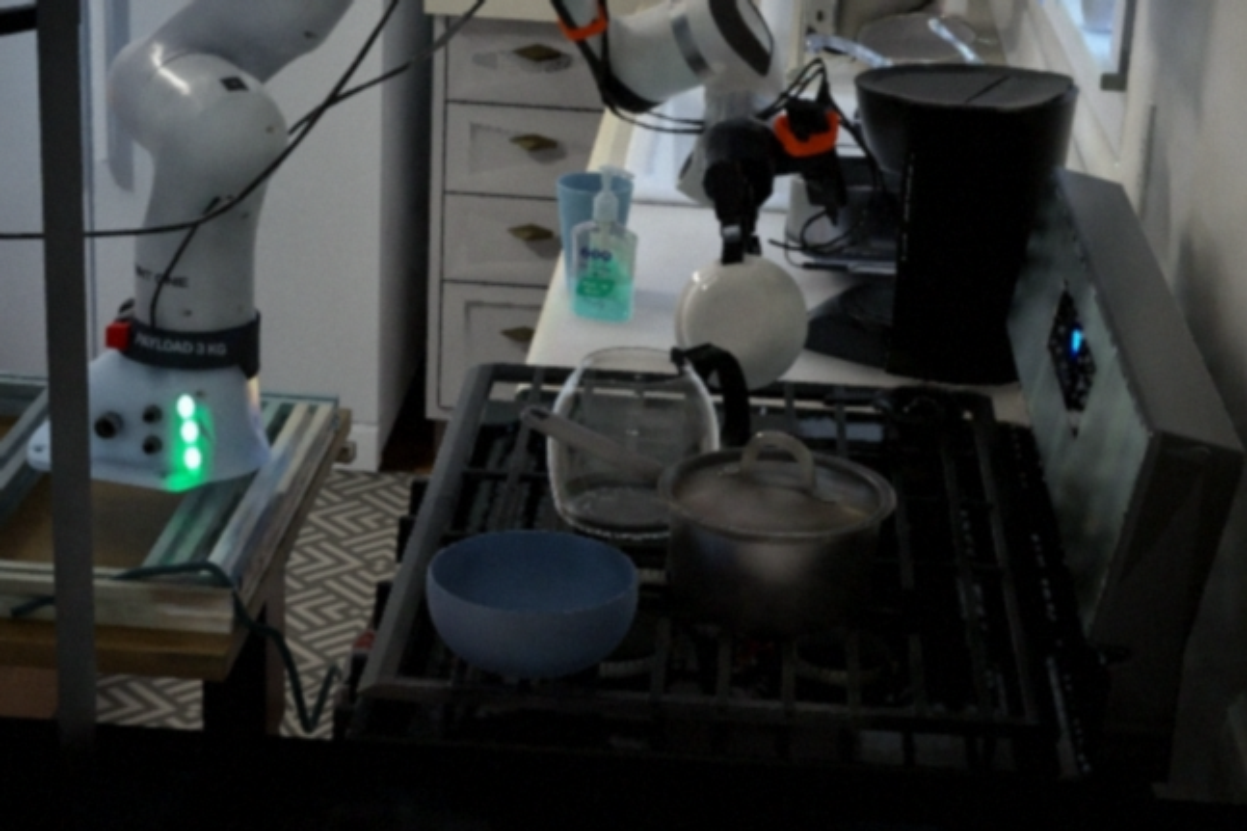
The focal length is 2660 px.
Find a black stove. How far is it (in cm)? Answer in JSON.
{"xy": [448, 693], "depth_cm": 202.4}
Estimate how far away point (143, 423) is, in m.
2.45
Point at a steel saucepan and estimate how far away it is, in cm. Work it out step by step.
Pixel: (793, 575)
Opposite edges: (671, 568), (871, 583)
Span in the image = √((871 - 671)² + (583 - 568)²) = 201 px
Physical span ≈ 16.4 cm
Distance = focal length · physical span / span in the image = 2660 · 16.4 / 201 = 217.0 cm
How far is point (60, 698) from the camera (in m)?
1.84
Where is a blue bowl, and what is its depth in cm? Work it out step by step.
Pixel: (544, 602)
Opposite edges: (427, 604), (635, 604)
Span in the image = 635 - 427 = 208 px
Physical span ≈ 15.9 cm
Distance = focal length · physical span / span in the image = 2660 · 15.9 / 208 = 203.3 cm
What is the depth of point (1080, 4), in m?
3.46
